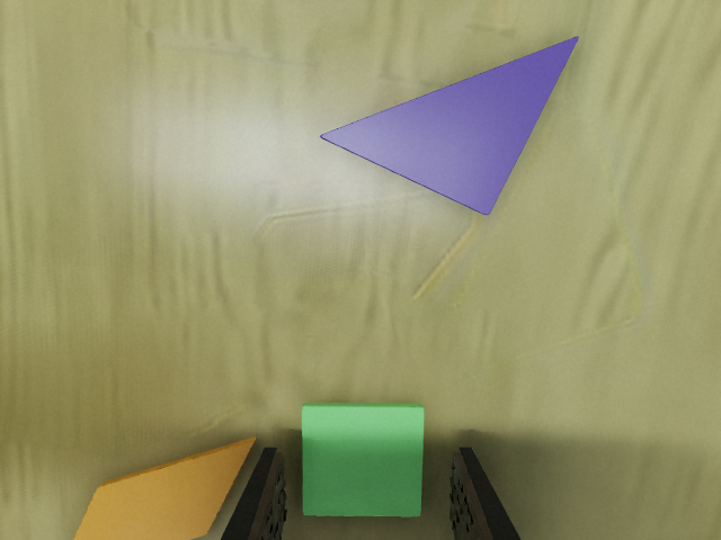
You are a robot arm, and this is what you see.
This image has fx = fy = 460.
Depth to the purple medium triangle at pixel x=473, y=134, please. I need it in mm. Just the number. 141
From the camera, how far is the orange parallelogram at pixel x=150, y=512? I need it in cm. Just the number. 16.4
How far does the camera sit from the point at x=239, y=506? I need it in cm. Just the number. 11.9
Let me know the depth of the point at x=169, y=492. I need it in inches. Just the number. 6.4
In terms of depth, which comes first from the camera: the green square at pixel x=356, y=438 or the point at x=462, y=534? point at x=462, y=534
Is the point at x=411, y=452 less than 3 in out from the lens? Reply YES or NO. NO
